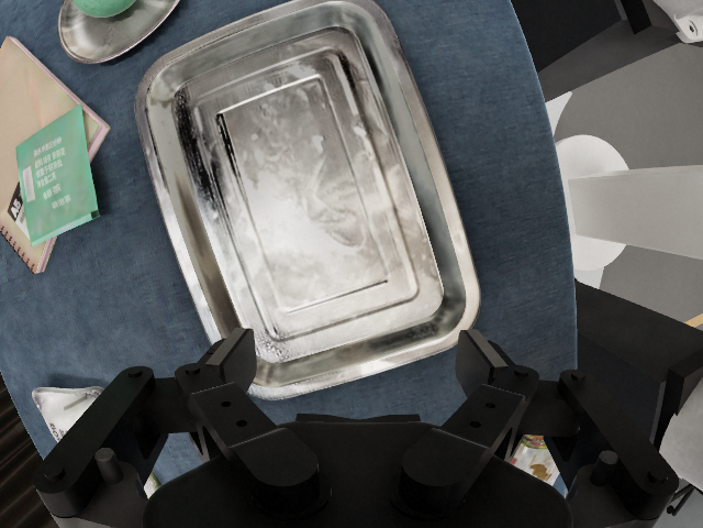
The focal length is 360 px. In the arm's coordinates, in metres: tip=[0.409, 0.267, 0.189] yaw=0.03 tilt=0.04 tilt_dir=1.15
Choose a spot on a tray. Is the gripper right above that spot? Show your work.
Tray: at (226, 122)
Going straight down, the gripper lands at: (353, 294)
Gap right in the picture ~ -0.088 m
Gap up in the picture ~ 0.118 m
Picture right, in the arm's axes = (cos(yaw), sin(yaw)) = (cos(0.03), sin(0.03)) = (1.000, 0.030)
Picture up, in the arm's axes = (-sin(yaw), cos(yaw)) = (-0.030, 1.000)
Move = gap right * picture right + gap up * picture up = -0.088 * (1.000, 0.030) + 0.118 * (-0.030, 1.000) = (-0.092, 0.115) m
Target = tip + move = (0.409, 0.267) + (-0.092, 0.115) = (0.317, 0.382) m
Distance to move = sqrt((-0.092)**2 + 0.115**2) = 0.147 m
Lined up (within 0.02 m)? 0.147 >= 0.02, so no
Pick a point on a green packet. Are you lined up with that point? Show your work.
Green packet: at (62, 150)
Going straight down, the gripper lands at: (353, 294)
Gap right in the picture ~ -0.224 m
Gap up in the picture ~ 0.111 m
Picture right, in the arm's axes = (cos(yaw), sin(yaw)) = (cos(0.03), sin(0.03)) = (1.000, 0.030)
Picture up, in the arm's axes = (-sin(yaw), cos(yaw)) = (-0.030, 1.000)
Move = gap right * picture right + gap up * picture up = -0.224 * (1.000, 0.030) + 0.111 * (-0.030, 1.000) = (-0.227, 0.104) m
Target = tip + move = (0.409, 0.267) + (-0.227, 0.104) = (0.182, 0.371) m
Distance to move = sqrt((-0.227)**2 + 0.104**2) = 0.250 m
Lined up (within 0.02 m)? 0.250 >= 0.02, so no
